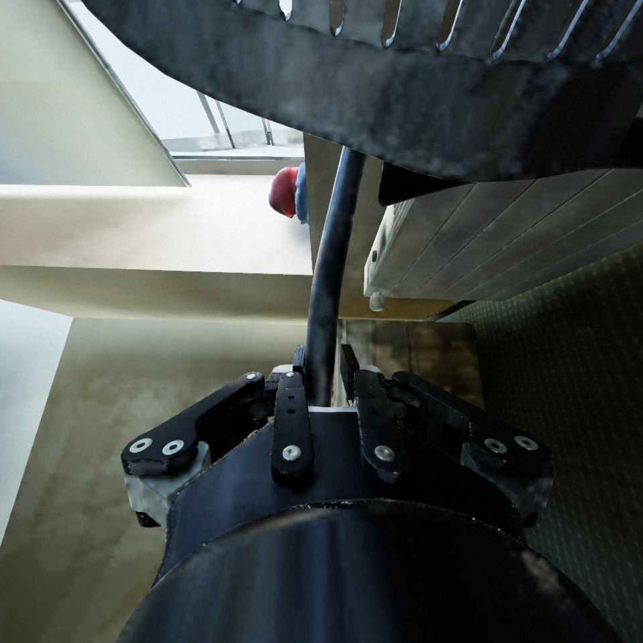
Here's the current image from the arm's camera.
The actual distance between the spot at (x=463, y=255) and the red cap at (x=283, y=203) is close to 58.3 cm.
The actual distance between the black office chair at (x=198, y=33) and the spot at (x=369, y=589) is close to 21.2 cm.
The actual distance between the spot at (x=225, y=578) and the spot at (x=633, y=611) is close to 106.9 cm.
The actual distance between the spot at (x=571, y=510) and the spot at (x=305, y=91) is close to 110.4 cm.
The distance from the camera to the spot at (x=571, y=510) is 64.6 cm.
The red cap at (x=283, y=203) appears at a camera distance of 75.2 cm.
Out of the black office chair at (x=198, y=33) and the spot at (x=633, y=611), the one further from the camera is the spot at (x=633, y=611).
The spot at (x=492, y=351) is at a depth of 94.7 cm.
